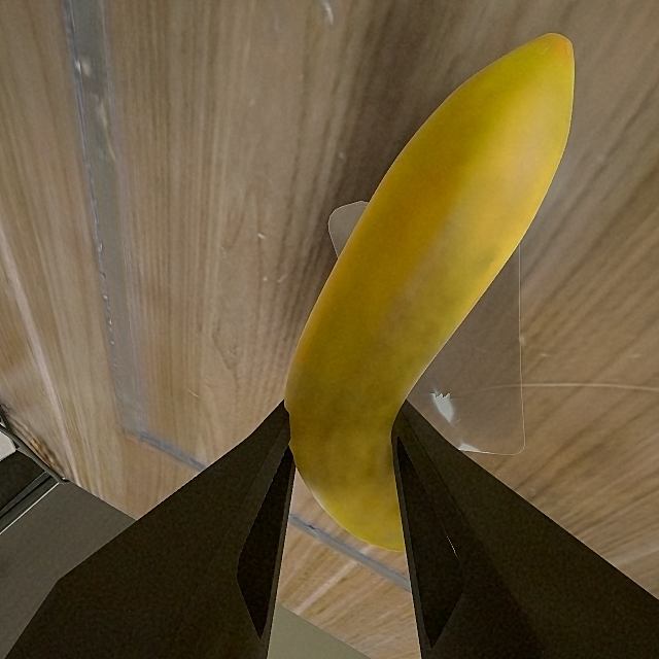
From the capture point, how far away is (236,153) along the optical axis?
0.426 feet

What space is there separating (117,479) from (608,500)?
18.04 inches

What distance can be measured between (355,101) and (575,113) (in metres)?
0.071

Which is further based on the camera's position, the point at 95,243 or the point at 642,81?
the point at 95,243

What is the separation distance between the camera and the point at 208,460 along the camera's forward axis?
265mm

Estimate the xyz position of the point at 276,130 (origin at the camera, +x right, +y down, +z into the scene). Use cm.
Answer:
(-2.2, -8.2, 12.0)

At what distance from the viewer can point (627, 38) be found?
8.2cm

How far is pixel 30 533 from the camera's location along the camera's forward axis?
4.000ft

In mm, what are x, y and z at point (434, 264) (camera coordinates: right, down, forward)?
(19, -12, 53)

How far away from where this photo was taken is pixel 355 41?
3.93 inches

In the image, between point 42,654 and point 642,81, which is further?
point 642,81

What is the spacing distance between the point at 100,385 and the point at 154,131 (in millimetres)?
226

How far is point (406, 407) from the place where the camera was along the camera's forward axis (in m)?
0.093

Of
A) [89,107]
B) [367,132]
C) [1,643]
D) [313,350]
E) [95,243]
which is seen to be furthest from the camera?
[1,643]

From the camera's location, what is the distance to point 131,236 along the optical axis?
0.559 ft

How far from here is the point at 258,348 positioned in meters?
0.181

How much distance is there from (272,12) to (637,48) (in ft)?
0.371

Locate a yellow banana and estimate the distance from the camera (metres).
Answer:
[366, 362], 0.066 metres
